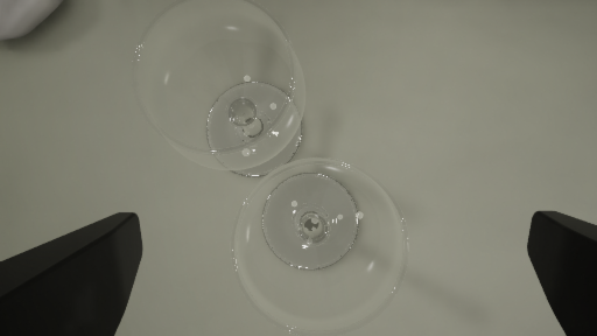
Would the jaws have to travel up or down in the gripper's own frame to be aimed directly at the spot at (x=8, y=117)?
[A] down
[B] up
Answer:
[A]
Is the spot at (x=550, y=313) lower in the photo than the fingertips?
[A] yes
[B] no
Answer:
[A]
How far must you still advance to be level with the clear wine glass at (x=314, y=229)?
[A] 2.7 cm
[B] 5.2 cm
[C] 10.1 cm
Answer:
[C]
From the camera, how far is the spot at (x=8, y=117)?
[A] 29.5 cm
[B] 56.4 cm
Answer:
[A]
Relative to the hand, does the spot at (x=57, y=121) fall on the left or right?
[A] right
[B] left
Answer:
[B]
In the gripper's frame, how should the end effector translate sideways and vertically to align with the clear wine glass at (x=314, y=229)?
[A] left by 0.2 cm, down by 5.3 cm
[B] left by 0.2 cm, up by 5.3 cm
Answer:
[A]
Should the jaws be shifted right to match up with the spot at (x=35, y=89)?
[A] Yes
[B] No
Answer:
[B]
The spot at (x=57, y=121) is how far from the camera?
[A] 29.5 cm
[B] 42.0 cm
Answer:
[A]
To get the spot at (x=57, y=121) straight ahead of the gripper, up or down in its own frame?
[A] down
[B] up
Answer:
[A]
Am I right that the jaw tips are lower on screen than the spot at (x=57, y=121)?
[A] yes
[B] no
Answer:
[A]
